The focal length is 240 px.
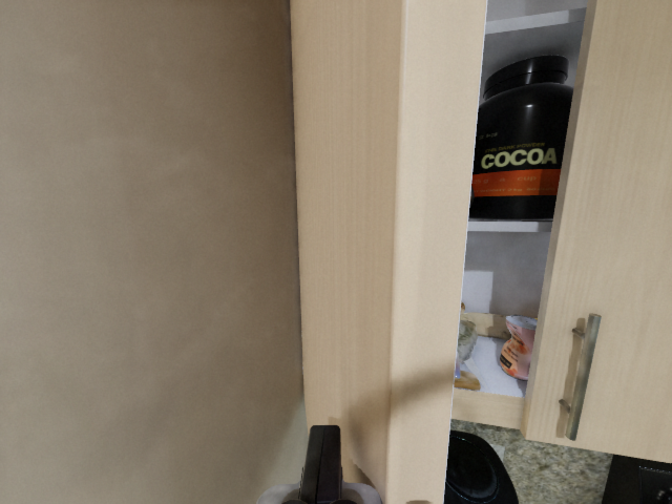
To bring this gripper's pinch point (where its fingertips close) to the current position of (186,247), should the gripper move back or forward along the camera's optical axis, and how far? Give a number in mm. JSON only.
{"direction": "forward", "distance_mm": 100}

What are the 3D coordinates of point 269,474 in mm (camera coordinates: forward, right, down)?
(372, -105, 349)

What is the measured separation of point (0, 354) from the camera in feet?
0.343

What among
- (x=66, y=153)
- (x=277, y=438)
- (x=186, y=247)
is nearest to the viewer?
(x=66, y=153)

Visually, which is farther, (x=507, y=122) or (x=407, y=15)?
(x=507, y=122)

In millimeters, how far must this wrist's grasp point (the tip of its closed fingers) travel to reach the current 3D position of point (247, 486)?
324

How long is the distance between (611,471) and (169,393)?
1.156 m

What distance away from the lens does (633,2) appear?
0.968ft

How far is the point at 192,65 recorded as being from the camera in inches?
7.92

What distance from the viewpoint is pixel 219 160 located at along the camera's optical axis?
0.238 meters

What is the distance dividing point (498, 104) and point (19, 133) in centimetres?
59.3

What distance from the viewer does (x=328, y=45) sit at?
0.367 ft

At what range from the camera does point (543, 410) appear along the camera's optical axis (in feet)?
1.324

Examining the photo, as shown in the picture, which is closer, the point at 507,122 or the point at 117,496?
the point at 117,496

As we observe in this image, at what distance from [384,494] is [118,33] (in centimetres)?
26.2

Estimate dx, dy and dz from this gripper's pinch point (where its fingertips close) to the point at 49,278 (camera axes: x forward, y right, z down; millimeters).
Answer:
(19, -139, -71)

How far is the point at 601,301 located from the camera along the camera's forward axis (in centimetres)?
35.9

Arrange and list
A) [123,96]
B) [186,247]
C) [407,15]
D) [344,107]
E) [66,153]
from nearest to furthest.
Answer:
[407,15] < [344,107] < [66,153] < [123,96] < [186,247]

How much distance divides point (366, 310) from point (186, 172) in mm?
202

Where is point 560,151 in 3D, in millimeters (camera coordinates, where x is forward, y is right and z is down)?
(410, 387, -173)

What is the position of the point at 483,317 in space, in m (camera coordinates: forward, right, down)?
(0.640, 0.398, 0.177)

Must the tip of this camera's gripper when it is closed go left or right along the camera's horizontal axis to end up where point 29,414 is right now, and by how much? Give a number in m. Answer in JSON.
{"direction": "left", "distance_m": 0.143}

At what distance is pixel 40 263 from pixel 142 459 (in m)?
0.153

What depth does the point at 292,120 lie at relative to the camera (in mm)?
414

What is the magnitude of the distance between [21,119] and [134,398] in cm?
17.0

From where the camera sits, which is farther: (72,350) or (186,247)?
(186,247)

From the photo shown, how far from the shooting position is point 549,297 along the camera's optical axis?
372mm
